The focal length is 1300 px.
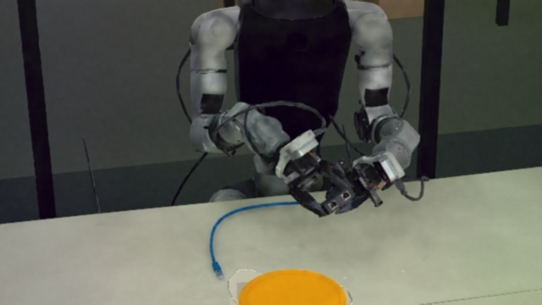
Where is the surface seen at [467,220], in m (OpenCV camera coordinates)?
(0.341, 0.119, 2.258)

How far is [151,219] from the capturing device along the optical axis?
227.5 cm

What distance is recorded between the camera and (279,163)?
213.8 centimetres

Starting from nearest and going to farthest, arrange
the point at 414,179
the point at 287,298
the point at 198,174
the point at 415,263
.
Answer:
the point at 287,298 < the point at 415,263 < the point at 414,179 < the point at 198,174

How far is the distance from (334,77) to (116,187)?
5.658 ft

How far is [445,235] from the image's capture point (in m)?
2.21

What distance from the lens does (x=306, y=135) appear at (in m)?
2.08

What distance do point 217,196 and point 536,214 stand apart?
61.9 centimetres

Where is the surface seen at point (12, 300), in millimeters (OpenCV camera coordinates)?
(-408, 233, 2046)

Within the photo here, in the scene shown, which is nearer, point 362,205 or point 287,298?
point 287,298

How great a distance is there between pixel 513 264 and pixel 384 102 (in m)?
0.45

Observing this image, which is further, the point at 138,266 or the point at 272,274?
the point at 138,266

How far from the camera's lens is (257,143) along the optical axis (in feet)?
7.11

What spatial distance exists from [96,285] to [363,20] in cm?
68.7

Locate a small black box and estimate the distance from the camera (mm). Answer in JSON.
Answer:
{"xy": [330, 203], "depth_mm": 2110}

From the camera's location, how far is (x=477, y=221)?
7.397 ft

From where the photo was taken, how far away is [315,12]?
2.32 m

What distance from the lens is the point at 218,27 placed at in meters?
2.30
